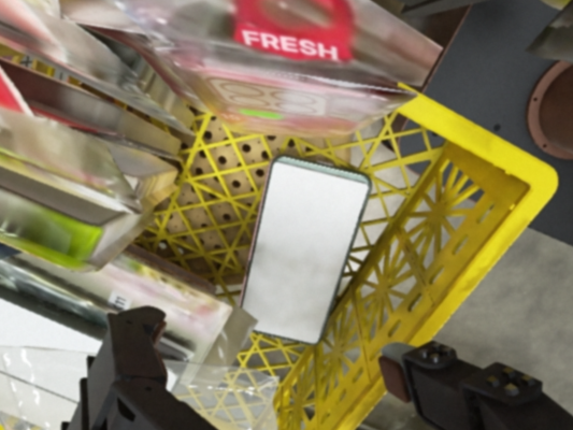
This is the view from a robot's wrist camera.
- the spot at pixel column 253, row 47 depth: 13 cm.
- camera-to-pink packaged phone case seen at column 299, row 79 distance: 13 cm.
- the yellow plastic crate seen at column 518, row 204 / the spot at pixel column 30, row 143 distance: 22 cm.
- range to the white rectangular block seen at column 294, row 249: 33 cm.
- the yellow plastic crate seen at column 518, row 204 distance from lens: 20 cm.
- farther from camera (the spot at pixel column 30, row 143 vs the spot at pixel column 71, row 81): The spot at pixel column 71, row 81.
